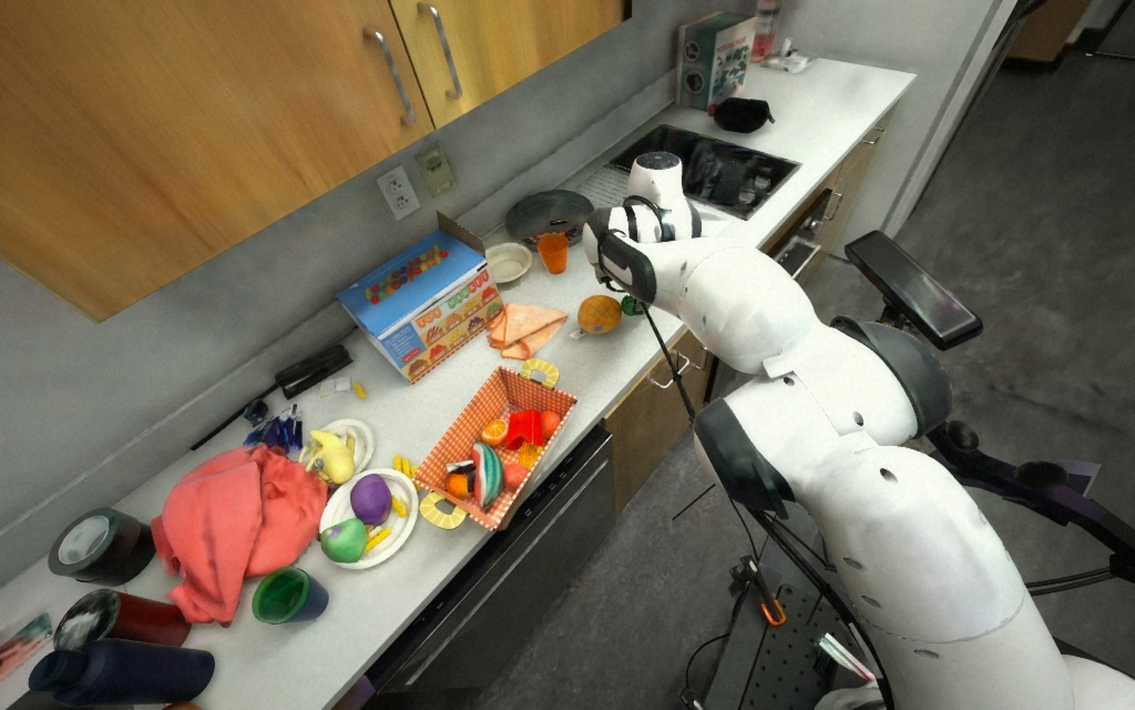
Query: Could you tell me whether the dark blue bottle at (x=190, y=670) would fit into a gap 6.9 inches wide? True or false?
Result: true
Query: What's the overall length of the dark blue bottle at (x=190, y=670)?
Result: 7 inches
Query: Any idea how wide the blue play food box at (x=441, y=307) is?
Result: 12 inches
